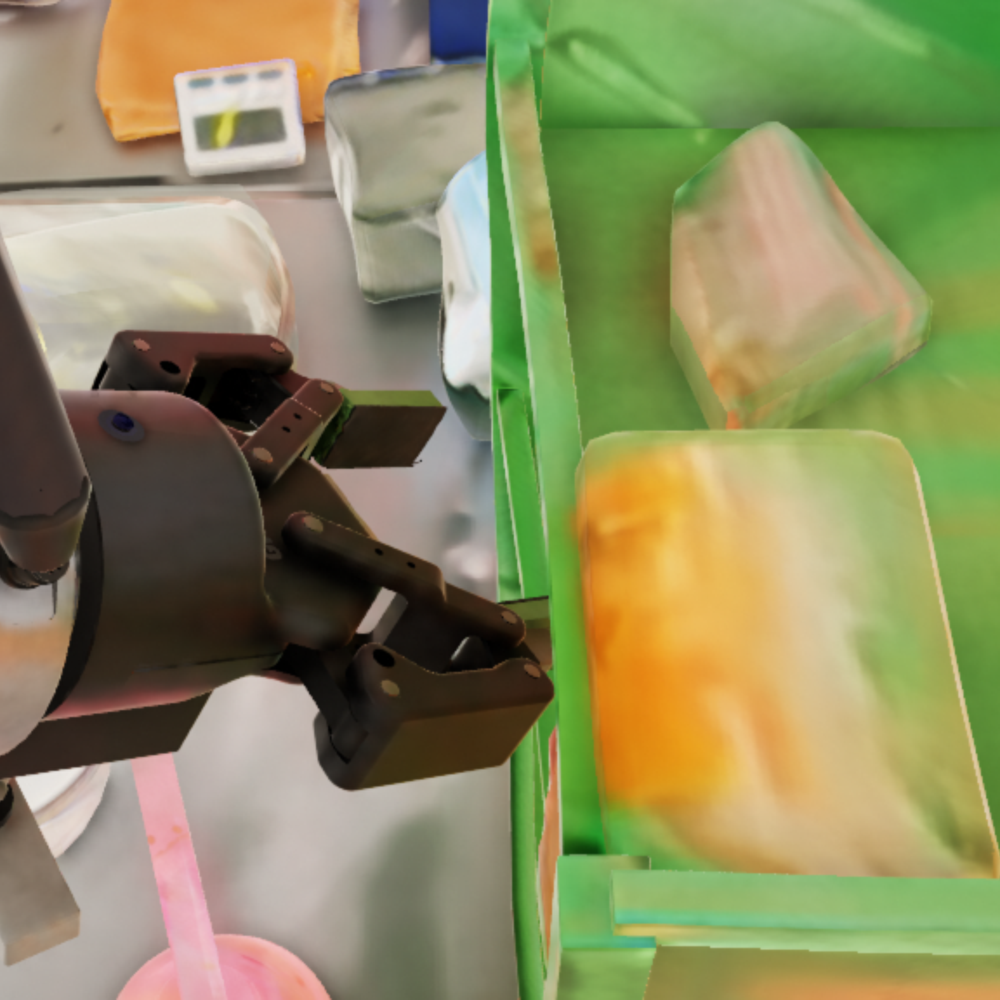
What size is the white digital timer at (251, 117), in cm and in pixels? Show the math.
True size: about 7.0 cm
Edge pixels: (179, 126), (300, 111)
Apparent size = sqrt((300 - 179)^2 + (126 - 111)^2) = 122 px
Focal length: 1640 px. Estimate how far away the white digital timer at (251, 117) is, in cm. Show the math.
Depth = focal length * true size / apparent size = 1640 * 7.0 / 122 = 94.1 cm
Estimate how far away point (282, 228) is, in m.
0.922
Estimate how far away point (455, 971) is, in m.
0.664
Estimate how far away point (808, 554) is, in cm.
33.9
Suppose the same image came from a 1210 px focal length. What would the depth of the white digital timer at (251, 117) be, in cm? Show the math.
Depth = focal length * true size / apparent size = 1210 * 7.0 / 122 = 69.4 cm
